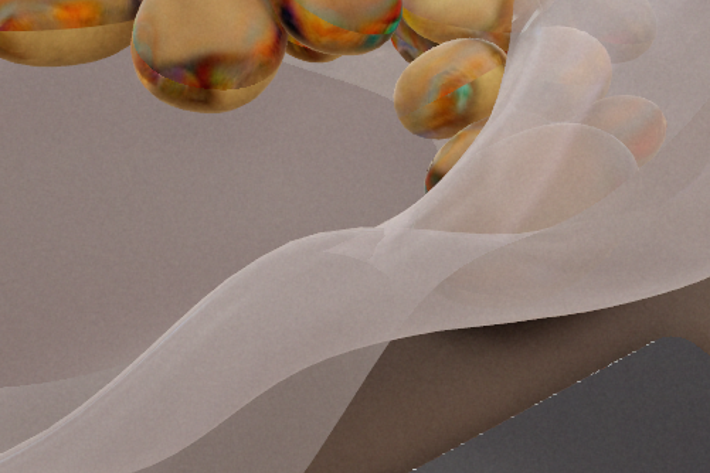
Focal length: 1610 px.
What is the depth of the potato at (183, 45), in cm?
59.0
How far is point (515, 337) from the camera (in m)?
0.520
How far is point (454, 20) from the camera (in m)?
0.592
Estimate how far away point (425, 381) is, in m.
0.499
